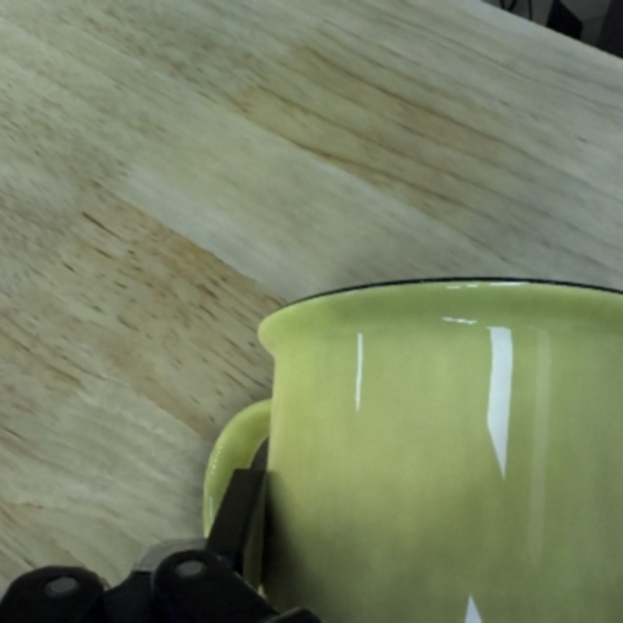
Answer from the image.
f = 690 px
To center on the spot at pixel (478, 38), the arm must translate right.
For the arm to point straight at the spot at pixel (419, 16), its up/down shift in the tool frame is 0.13 m up.
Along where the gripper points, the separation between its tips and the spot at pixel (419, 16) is 0.12 m.
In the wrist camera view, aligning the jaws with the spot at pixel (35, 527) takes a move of 0.12 m left and 0.03 m down.
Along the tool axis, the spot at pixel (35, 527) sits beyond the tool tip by 0.04 m.
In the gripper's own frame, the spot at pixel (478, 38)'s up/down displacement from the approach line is 0.12 m up.
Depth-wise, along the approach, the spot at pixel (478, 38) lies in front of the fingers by 0.12 m.
